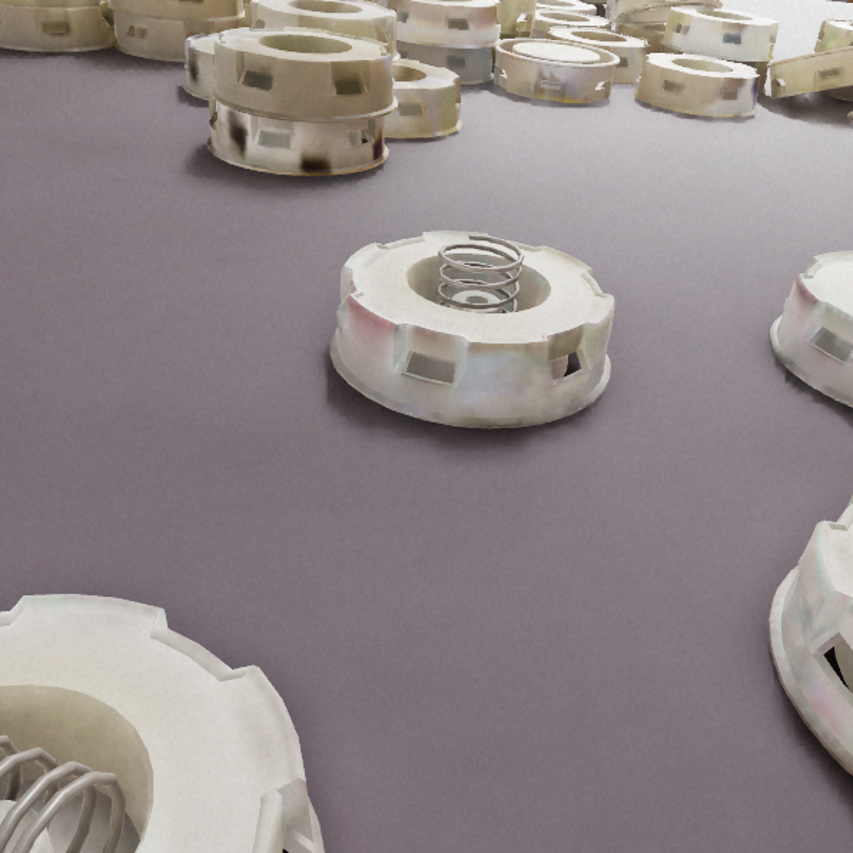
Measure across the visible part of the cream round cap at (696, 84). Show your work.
Physical span ≈ 6.2 cm
Edges: (639, 75), (758, 95)
Span in pixels = √((758 - 639)² + (95 - 75)²) = 121 px
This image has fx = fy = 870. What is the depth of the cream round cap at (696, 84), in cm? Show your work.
Depth = focal length × physical span / span in pixels = 870 × 6.2 / 121 = 44.6 cm
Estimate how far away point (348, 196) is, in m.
0.289
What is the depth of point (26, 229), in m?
0.240
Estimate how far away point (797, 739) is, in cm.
12.2
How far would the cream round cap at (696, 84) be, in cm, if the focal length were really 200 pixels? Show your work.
Depth = focal length × physical span / span in pixels = 200 × 6.2 / 121 = 10.2 cm
